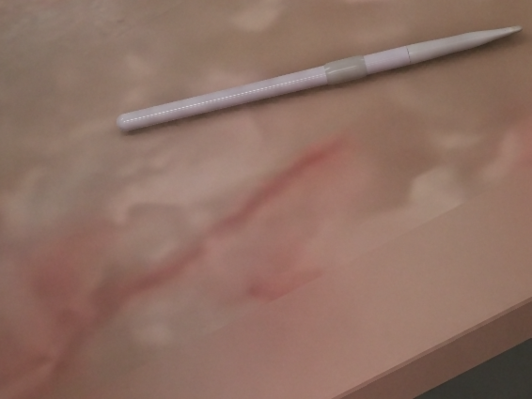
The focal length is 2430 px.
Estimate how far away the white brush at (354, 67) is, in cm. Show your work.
Actual size ≈ 15.2 cm
Edge pixels: (117, 127), (520, 26)
Size in pixels = sqrt((520 - 117)^2 + (127 - 26)^2) = 415 px
Depth = focal length * actual size / size in pixels = 2430 * 15.2 / 415 = 89.0 cm
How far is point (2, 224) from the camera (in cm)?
87.1
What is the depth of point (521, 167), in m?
0.850
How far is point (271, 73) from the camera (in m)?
0.900
